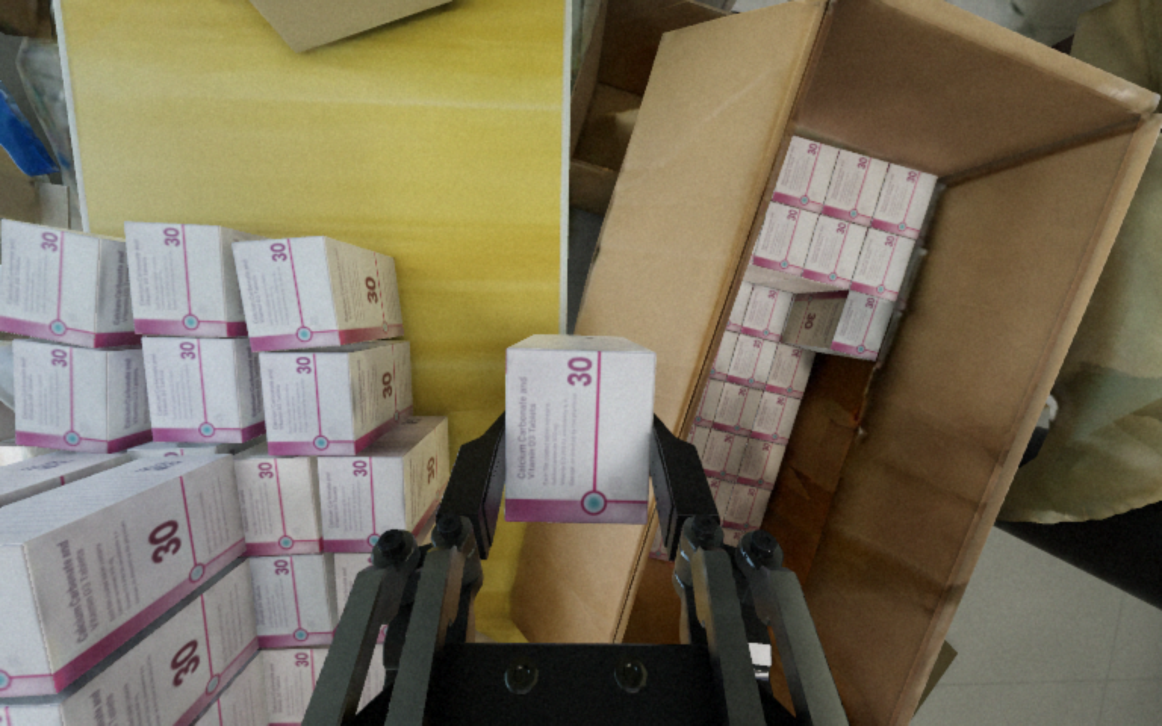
Question: Tell me how wide the medicine box at (x=598, y=392) is. Report lengths in cm.
Answer: ~5.0 cm

Question: How big is the medicine box at (x=598, y=392) along its longest side, in cm?
Answer: ~7.8 cm

Question: camera to the medicine box at (x=598, y=392) distance pls
Report lengths in cm.
Answer: ~13.8 cm

